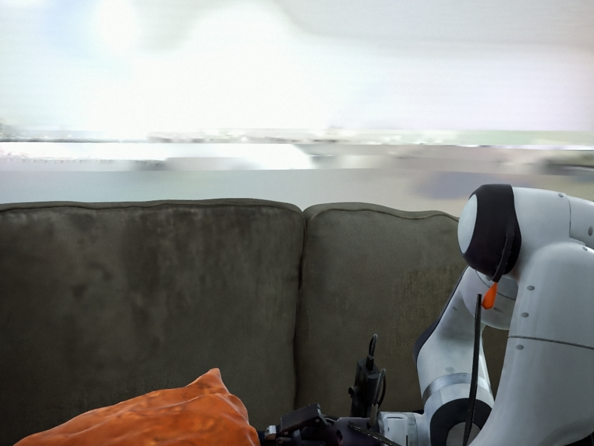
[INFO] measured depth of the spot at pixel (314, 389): 2.4 metres
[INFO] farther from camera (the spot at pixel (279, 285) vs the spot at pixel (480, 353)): the spot at pixel (279, 285)
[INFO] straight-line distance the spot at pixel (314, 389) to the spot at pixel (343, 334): 0.1 metres
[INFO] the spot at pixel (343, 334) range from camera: 2.4 metres
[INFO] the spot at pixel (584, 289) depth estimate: 1.4 metres
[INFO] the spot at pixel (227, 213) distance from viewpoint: 2.3 metres
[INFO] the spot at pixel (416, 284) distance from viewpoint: 2.4 metres
